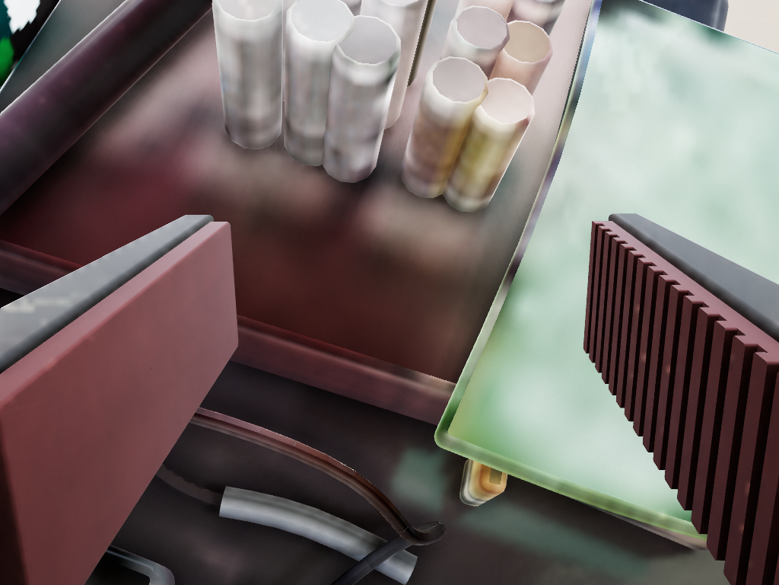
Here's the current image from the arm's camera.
Tell me which is closer to the gripper: the spot at (145, 17) or the dark cable.
[A] the dark cable
[B] the spot at (145, 17)
-> A
Across and up/down, how far is the spot at (450, 401) from where the TCP is pointing?
[A] 1.0 cm right, 4.3 cm up
[B] 1.0 cm right, 4.3 cm down
-> B
Euclidean distance, fingertips → the spot at (664, 207)?
[A] 17.0 cm
[B] 11.3 cm
-> B
With 2 cm more along my pointing direction, would I still be short of the spot at (450, 401)?
[A] No
[B] Yes
-> B
